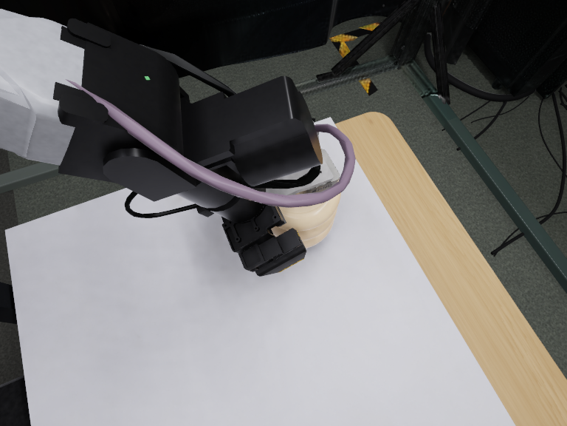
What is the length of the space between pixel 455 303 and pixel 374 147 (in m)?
0.261

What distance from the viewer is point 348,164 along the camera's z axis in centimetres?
24.2

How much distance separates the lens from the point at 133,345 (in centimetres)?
41.3

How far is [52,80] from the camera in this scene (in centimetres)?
16.4

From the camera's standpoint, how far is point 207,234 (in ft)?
1.545

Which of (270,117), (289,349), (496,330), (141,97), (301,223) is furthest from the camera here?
(496,330)

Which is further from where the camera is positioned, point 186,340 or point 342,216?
point 342,216

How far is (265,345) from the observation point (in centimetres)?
41.7

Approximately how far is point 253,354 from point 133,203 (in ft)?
0.874

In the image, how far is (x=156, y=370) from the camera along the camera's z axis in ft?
1.323

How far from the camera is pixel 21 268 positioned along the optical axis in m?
0.447

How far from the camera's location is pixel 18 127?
16.6 cm

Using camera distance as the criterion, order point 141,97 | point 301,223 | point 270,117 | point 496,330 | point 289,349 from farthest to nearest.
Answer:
point 496,330 → point 289,349 → point 301,223 → point 270,117 → point 141,97

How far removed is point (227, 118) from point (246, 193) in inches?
2.69

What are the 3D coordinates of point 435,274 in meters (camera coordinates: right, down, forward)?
(0.213, 0.085, 0.476)

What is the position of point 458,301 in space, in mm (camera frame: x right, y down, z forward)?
(237, 120, 462)

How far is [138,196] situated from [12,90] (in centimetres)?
35.0

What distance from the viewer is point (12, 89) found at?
0.502 ft

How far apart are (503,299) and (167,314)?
0.446 meters

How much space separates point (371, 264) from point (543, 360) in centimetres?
24.5

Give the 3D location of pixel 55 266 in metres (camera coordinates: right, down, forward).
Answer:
(-0.300, 0.070, 0.449)

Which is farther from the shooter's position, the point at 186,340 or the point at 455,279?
the point at 455,279

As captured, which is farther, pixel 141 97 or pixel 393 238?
pixel 393 238
